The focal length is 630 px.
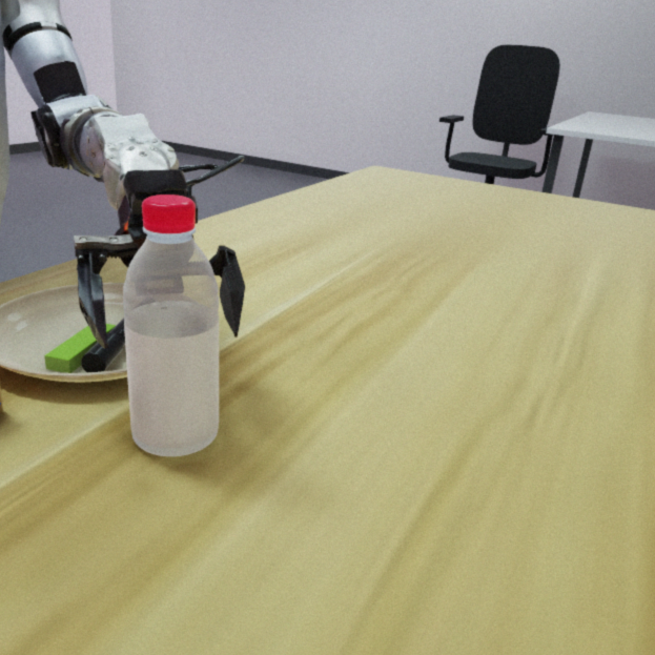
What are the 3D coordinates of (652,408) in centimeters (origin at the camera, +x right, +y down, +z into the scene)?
(27.4, 6.8, 53.2)

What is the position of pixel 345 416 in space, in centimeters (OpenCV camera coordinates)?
(1.4, 6.9, 48.5)

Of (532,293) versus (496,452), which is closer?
(496,452)

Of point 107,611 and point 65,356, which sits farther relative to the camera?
point 65,356

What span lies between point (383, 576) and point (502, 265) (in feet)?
1.987

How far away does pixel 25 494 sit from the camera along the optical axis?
38.0 cm

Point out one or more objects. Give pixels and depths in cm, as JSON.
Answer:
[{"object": "bottle", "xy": [189, 341], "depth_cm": 38.9}]

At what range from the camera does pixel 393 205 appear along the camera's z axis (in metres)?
1.147

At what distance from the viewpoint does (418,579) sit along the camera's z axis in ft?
1.121

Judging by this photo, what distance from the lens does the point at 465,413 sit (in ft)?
1.648

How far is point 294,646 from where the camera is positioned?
299 mm

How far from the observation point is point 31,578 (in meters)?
0.323

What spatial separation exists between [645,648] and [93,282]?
380 millimetres

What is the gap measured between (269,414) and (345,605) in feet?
0.599

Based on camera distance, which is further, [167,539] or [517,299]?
[517,299]

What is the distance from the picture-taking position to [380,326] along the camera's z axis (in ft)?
2.122

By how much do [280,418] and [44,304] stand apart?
0.286 m

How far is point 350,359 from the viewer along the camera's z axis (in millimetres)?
575
